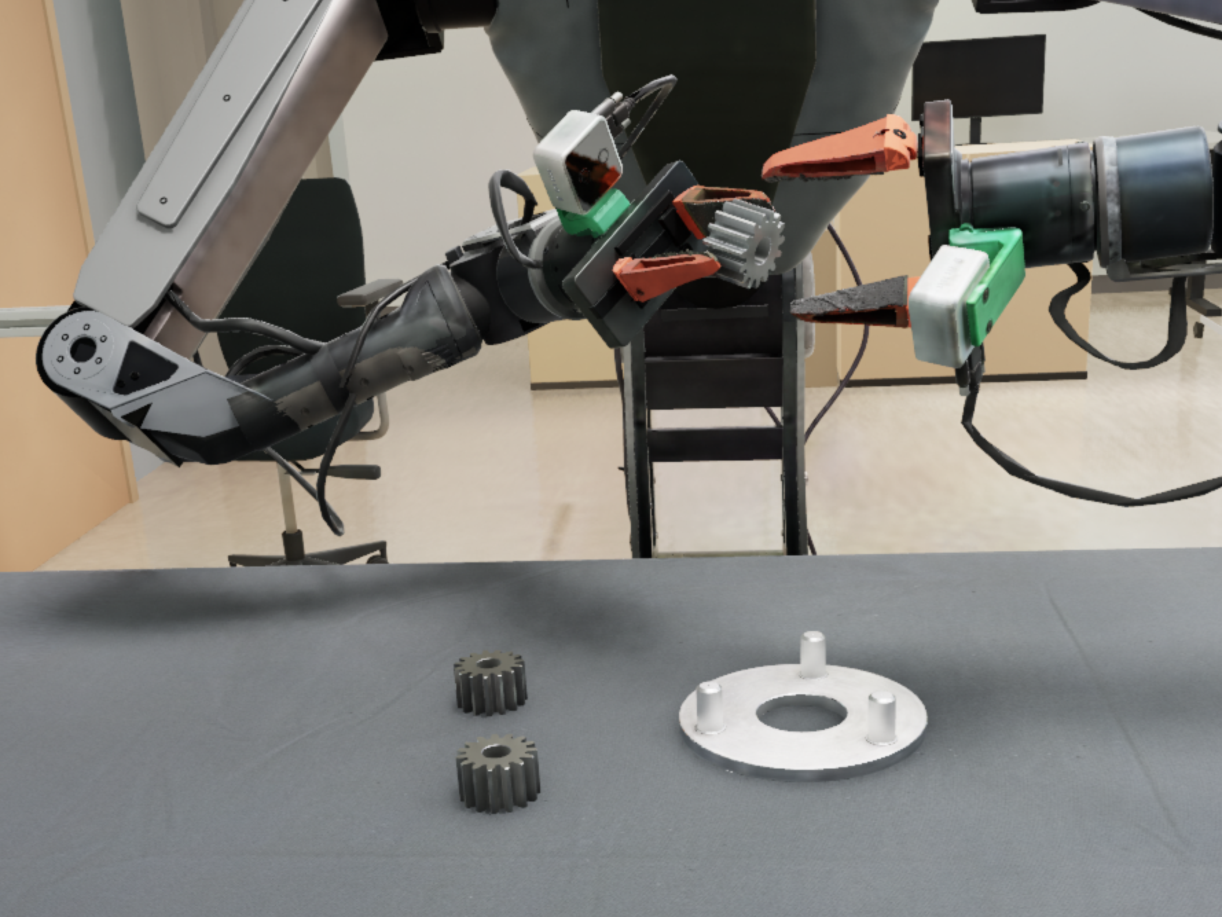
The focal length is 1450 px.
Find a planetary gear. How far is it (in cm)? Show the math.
Pixel: (744, 266)
Edge pixels: (730, 281), (755, 205)
Size in the image = √((755 − 730)² + (281 − 205)²) = 80 px
Real size ≈ 4.2 cm
Depth = focal length × real size ÷ size in the image = 1450 × 4.2 ÷ 80 = 76.1 cm
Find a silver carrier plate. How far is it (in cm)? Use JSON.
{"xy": [758, 752], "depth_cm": 76.8}
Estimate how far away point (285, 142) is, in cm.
100.5
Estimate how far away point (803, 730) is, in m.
0.807
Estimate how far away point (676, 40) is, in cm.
103.1
